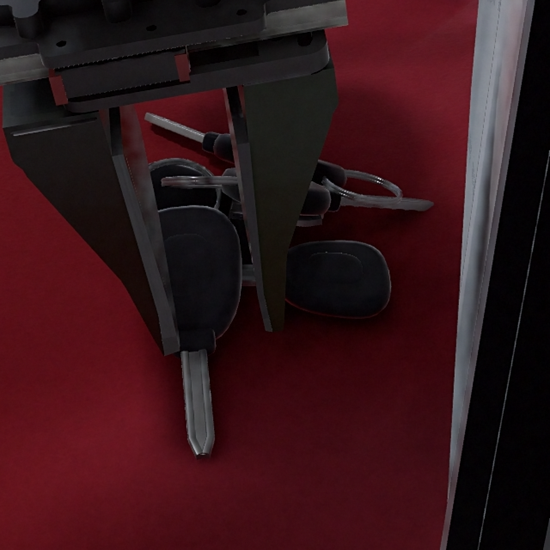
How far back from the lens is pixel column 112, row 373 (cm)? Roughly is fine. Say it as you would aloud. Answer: Forty-six centimetres.
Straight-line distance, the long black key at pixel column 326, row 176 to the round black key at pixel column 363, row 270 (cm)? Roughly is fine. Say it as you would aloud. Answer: Four centimetres.
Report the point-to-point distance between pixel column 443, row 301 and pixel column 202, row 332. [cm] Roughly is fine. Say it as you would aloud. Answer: Seven centimetres.
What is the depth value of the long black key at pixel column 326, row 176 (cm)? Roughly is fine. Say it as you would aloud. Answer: Fifty-one centimetres.
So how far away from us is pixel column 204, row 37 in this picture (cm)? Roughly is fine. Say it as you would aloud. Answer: Thirty-eight centimetres.
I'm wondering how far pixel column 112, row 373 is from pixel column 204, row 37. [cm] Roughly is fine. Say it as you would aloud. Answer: Twelve centimetres.
